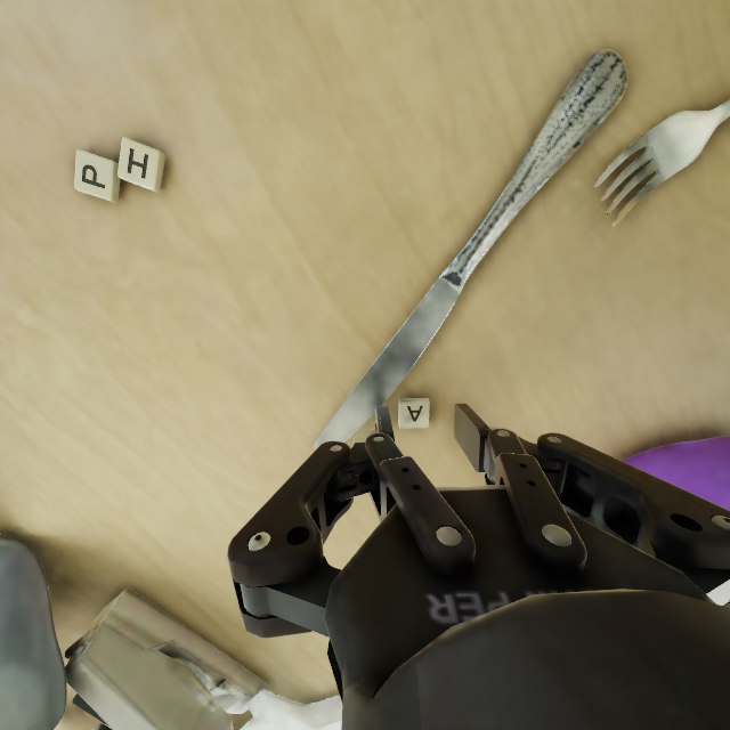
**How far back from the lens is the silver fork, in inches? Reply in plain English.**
The silver fork is at a depth of 5.7 inches.

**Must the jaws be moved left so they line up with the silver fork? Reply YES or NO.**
NO.

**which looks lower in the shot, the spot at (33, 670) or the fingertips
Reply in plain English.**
In the shot, the spot at (33, 670) appears lower than the fingertips.

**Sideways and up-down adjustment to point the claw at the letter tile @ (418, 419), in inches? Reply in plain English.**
In the plane at right angles to the fingers, the tool must move to align with the letter tile @ (418, 419) by 0.0 inches to the left and 0.1 inches down.

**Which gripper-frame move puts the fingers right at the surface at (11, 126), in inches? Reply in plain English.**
In the tool frame, the surface at (11, 126) is offset from the fingertips by 8.2 inches to the left, 6.1 inches up and 0.4 inches forward.

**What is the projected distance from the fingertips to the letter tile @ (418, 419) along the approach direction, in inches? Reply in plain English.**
The along-axis distance from the fingertips to the letter tile @ (418, 419) works out to 0.2 inches.

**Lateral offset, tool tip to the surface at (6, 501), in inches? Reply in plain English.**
Lining my fingers up with the surface at (6, 501) takes a sideways move of 11.0 inches to the left.

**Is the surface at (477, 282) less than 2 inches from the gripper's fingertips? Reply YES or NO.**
NO.

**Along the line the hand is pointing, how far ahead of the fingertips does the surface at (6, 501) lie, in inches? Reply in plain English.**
Measured along the approach axis, the fingertips are short of the surface at (6, 501) by 0.4 inches.

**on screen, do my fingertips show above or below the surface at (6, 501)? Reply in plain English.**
In the picture, the fingertips are above the surface at (6, 501).

